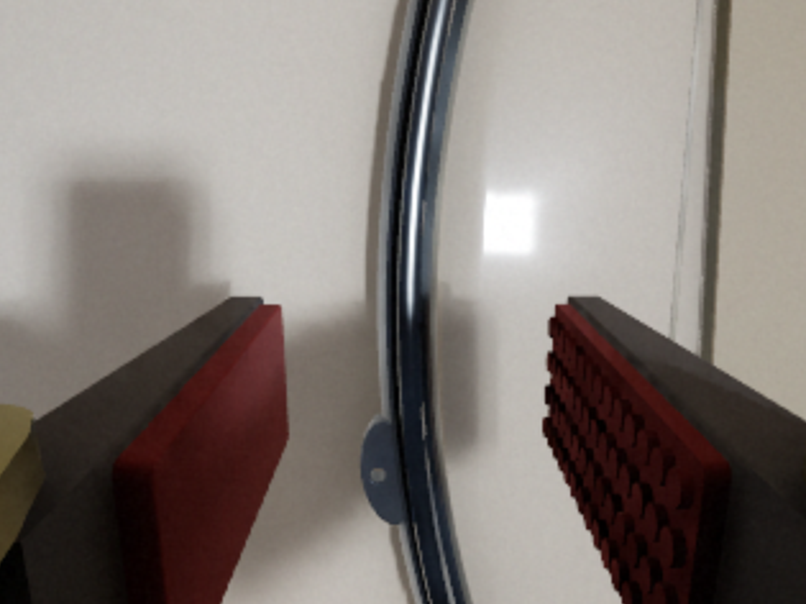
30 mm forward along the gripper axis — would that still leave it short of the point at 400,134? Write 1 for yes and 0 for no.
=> 1
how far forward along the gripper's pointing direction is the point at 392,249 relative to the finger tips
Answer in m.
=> 0.055
